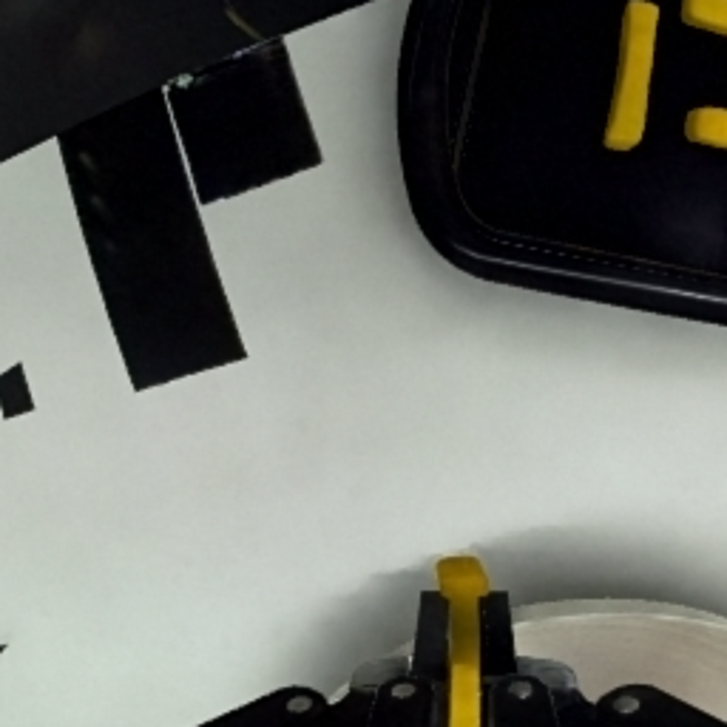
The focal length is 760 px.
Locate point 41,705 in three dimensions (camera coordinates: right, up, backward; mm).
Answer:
(-161, -175, -333)

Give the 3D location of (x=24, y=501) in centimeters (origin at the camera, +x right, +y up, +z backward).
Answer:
(-14.8, -6.5, -31.0)

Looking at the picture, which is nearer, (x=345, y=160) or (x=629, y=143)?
(x=629, y=143)

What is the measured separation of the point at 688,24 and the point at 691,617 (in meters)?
0.213

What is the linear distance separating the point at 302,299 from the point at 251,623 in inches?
5.42

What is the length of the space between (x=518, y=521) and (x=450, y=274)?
9.7 cm

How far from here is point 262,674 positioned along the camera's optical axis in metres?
0.309

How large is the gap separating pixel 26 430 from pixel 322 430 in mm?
129

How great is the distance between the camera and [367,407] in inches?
11.01

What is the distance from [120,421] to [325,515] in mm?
88

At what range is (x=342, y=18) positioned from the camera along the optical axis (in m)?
0.254

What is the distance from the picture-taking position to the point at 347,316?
0.900 feet

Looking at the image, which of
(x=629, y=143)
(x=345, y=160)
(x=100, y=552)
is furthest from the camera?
(x=100, y=552)

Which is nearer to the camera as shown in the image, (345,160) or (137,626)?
(345,160)

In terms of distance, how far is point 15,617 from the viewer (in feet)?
1.062

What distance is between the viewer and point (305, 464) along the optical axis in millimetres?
287

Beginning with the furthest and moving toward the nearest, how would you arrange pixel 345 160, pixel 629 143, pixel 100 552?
pixel 100 552 → pixel 345 160 → pixel 629 143

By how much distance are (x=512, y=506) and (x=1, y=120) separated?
1.104 meters

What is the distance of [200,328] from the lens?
28.3 centimetres

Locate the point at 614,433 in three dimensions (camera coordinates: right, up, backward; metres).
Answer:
(0.091, -0.028, -0.269)

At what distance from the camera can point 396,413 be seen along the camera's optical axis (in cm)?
27.9

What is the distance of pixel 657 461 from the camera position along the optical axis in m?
0.269
